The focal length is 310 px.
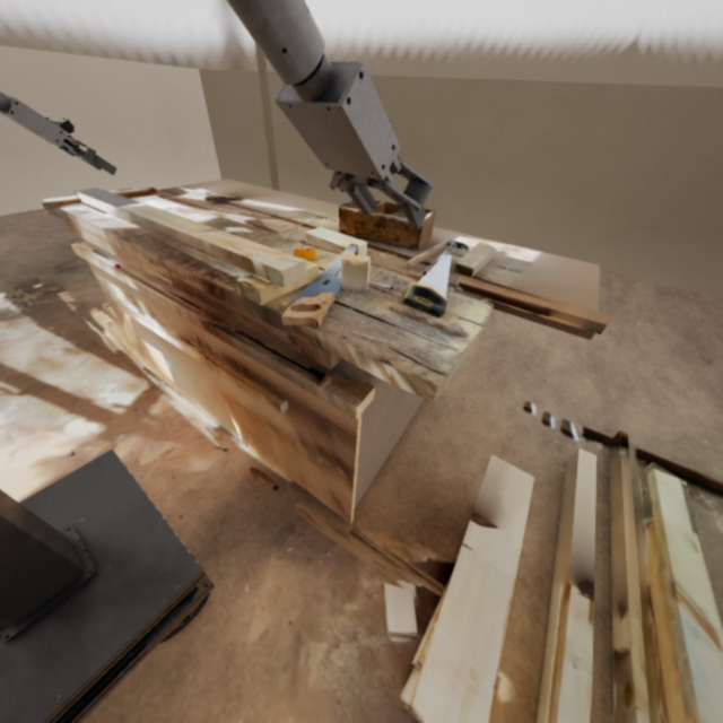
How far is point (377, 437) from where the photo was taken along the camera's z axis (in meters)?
1.253

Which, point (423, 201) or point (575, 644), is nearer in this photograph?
point (423, 201)

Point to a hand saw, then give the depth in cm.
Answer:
(316,308), 86.1 cm

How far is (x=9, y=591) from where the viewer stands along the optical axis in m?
0.657

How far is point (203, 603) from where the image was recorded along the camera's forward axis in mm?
1058

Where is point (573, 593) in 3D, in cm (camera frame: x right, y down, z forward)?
(72.5, 79.4, 106.4)

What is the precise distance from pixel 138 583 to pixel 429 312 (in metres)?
1.025

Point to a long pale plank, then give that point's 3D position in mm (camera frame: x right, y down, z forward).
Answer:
[220, 249], at (-431, -345, 953)

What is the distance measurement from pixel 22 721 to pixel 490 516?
1.215m

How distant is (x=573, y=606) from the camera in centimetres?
103.7

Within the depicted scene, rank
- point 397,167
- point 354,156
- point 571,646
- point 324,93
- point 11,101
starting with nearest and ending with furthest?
point 324,93 < point 354,156 < point 397,167 < point 11,101 < point 571,646

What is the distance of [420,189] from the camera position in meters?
0.371

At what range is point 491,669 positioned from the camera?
78.2cm

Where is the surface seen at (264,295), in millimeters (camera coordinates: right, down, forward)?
(-270, -185, 870)

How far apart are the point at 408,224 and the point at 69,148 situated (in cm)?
108.3

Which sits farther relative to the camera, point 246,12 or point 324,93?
point 324,93

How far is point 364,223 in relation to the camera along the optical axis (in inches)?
55.20

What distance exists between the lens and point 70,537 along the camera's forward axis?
84.3 cm

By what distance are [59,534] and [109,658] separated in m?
0.327

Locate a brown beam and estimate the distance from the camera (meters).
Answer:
(488,289), 1.029 meters
